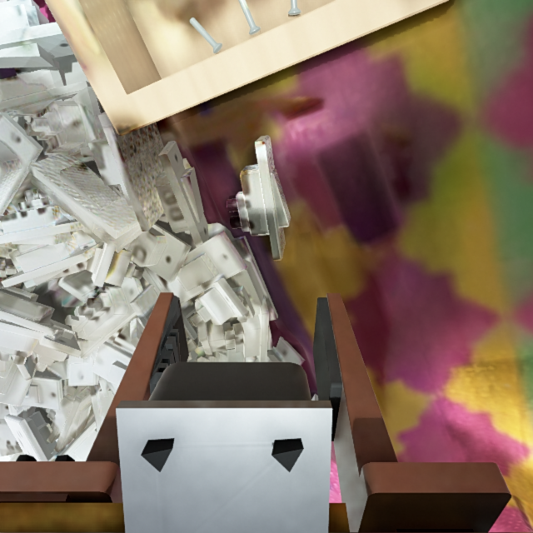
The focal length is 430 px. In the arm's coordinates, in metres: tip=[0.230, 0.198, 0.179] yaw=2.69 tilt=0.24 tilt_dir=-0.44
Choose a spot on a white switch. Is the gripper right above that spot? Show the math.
White switch: at (261, 215)
Where the gripper would land: (301, 195)
Gap right in the picture ≈ -0.013 m
Gap up in the picture ≈ 0.004 m
Picture right, in the arm's axes = (cos(yaw), sin(yaw)) = (cos(2.69), sin(2.69)) = (-0.900, 0.436)
Picture up, in the arm's axes = (-sin(yaw), cos(yaw)) = (-0.436, -0.900)
Move = gap right × picture right + gap up × picture up = -0.013 × (-0.900, 0.436) + 0.004 × (-0.436, -0.900) = (0.010, -0.009) m
New position = tip + move = (0.230, 0.198) + (0.010, -0.009) = (0.240, 0.189) m
Length of the move = √(0.010² + (-0.009)²) = 0.013 m
Lined up (within 0.02 m)? 0.013 < 0.02, so yes
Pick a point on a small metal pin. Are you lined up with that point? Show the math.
Small metal pin: at (216, 48)
Where the gripper would land: (301, 195)
Gap right in the picture ≈ -0.036 m
Gap up in the picture ≈ 0.070 m
Picture right, in the arm's axes = (cos(yaw), sin(yaw)) = (cos(2.69), sin(2.69)) = (-0.900, 0.436)
Picture up, in the arm's axes = (-sin(yaw), cos(yaw)) = (-0.436, -0.900)
Move = gap right × picture right + gap up × picture up = -0.036 × (-0.900, 0.436) + 0.070 × (-0.436, -0.900) = (0.002, -0.079) m
New position = tip + move = (0.230, 0.198) + (0.002, -0.079) = (0.232, 0.119) m
Length of the move = √(0.002² + (-0.079)²) = 0.079 m
Lined up (within 0.02 m)? 0.079 ≥ 0.02, so no
